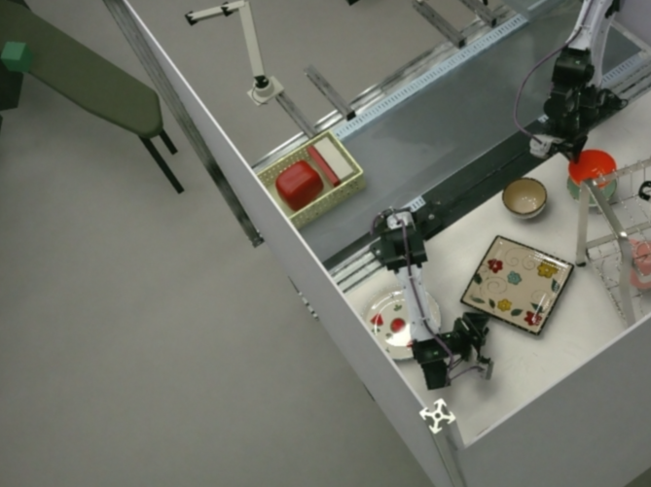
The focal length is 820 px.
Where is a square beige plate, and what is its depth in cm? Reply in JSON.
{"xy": [542, 277], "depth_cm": 205.7}
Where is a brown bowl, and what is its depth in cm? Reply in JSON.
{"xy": [526, 195], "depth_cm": 217.9}
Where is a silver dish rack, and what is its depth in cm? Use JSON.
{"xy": [618, 234], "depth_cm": 162.2}
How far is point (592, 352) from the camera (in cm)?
194.6
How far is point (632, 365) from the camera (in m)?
1.121
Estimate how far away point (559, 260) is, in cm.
205.8
